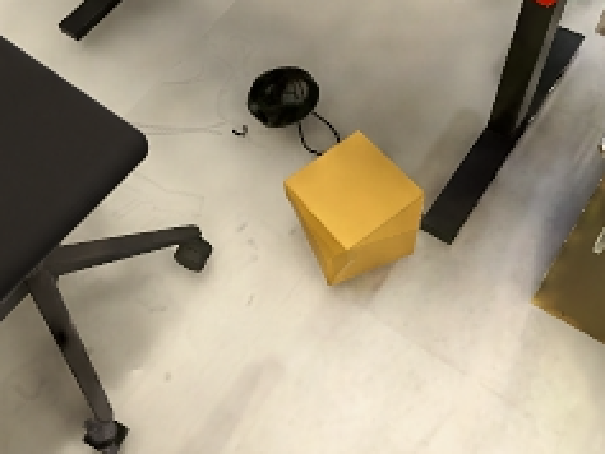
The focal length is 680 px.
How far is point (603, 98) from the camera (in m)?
1.456
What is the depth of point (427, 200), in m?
1.379
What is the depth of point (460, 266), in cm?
129.2
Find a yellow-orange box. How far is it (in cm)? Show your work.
Position in the image: (353, 187)
Edges: (332, 148), (386, 262)
Apparent span = √((386 − 332)² + (262 − 148)²) = 126 px
Real span ≈ 23.8 cm
Distance = focal length × real span ÷ apparent span = 680 × 23.8 ÷ 126 = 128.4 cm
